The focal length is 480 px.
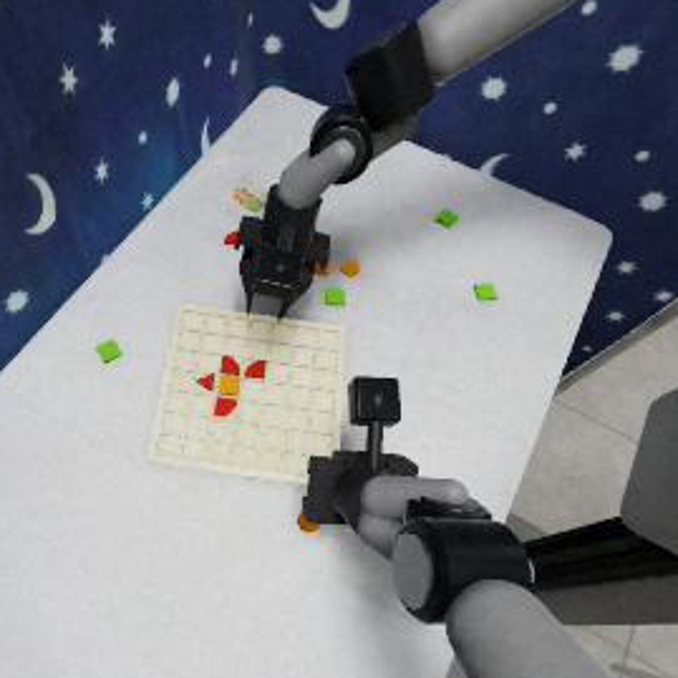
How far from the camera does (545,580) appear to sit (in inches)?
30.49

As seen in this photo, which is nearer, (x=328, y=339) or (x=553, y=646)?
(x=553, y=646)

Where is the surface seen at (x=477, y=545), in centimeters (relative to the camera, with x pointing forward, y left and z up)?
(29.0, -7.5, -12.3)

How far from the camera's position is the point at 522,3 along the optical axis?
47.1 centimetres

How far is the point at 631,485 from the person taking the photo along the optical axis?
541 millimetres

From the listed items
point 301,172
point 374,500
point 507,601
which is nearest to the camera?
point 507,601

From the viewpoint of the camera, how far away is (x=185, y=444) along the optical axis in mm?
519

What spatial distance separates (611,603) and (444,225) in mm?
582

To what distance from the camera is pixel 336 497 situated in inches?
17.03

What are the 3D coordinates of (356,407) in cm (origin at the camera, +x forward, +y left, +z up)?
(43.7, -0.8, -6.4)

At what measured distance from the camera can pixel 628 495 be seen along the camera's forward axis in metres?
0.53

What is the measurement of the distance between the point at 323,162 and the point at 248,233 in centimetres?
10.9

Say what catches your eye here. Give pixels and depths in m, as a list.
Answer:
- cream grid board (291, 404): 0.585 m

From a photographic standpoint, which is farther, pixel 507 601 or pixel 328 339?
pixel 328 339

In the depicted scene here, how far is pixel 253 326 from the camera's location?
0.63 m

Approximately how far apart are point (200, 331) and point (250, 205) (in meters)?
0.24

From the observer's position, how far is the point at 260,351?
616 mm

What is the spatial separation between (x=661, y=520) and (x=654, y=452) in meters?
0.07
